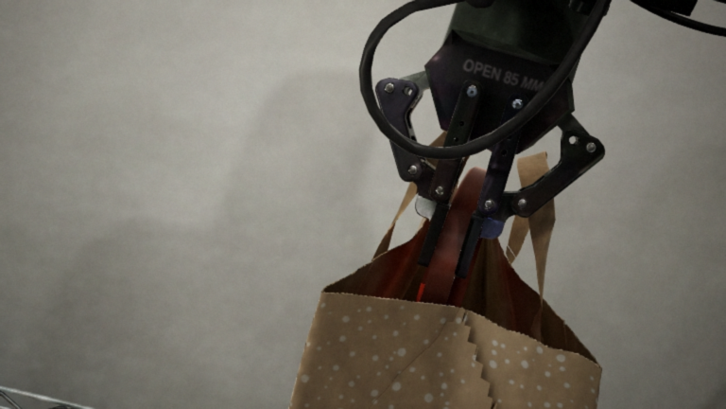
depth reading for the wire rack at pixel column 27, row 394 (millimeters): 843
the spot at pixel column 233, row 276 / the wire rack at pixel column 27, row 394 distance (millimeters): 231
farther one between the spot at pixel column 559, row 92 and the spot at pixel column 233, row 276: spot at pixel column 233, row 276
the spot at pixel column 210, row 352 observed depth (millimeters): 944
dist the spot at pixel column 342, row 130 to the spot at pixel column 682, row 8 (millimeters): 516
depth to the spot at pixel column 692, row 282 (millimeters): 880
